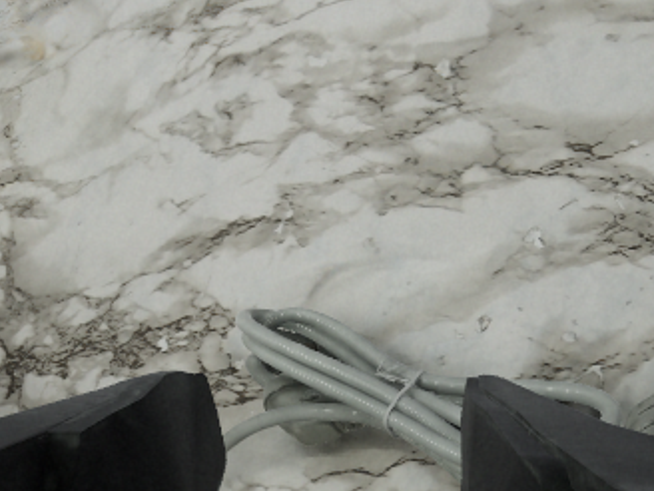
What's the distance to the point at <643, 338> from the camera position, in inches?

about 16.0 in

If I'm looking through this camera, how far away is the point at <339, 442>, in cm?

about 46.4 cm

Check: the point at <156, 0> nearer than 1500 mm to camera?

yes

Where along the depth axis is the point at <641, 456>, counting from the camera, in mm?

about 60 mm

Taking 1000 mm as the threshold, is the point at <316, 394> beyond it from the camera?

no

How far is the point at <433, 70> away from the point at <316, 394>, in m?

about 0.190 m

